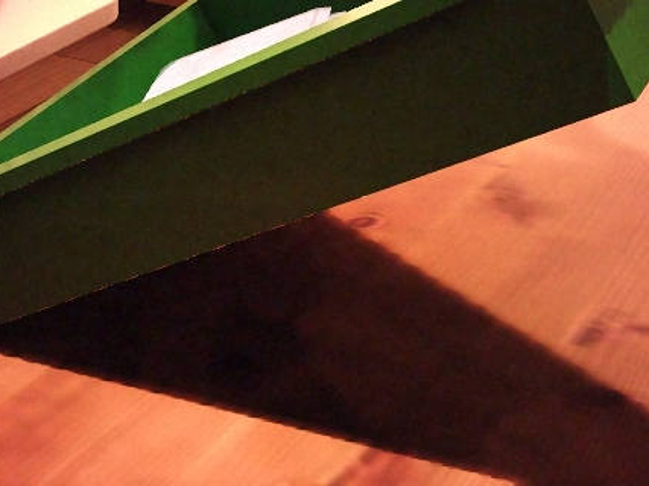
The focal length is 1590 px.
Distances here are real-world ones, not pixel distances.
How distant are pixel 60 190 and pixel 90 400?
0.291ft

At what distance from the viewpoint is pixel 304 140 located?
56.9 cm

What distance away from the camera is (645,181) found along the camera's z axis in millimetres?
887

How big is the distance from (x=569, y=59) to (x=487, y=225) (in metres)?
0.319

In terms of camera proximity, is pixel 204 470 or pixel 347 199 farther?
pixel 204 470

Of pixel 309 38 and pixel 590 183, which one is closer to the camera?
pixel 309 38

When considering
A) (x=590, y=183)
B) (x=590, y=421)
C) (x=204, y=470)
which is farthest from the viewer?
(x=590, y=183)

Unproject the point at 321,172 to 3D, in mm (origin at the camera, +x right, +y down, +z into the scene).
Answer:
(-1, -25, 572)

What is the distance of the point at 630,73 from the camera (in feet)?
1.669

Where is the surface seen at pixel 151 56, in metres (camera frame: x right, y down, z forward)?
(-0.091, -0.097, 0.832)

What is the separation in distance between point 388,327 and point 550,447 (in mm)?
112

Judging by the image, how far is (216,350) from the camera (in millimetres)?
695

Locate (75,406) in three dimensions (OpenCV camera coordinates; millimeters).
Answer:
(-102, 67, 648)

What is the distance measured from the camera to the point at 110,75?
80.3 cm

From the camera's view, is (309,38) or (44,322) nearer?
(309,38)

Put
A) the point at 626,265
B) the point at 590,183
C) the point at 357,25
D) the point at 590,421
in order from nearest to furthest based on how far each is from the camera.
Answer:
the point at 357,25 → the point at 590,421 → the point at 626,265 → the point at 590,183

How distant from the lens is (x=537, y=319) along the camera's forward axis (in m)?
0.735

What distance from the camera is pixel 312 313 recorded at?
2.394 feet

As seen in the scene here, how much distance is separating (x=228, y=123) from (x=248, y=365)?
14.3cm

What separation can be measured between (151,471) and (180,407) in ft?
0.155

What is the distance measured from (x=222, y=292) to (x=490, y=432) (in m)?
0.159

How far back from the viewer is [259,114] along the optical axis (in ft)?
1.876

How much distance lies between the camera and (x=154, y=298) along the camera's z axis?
735 mm
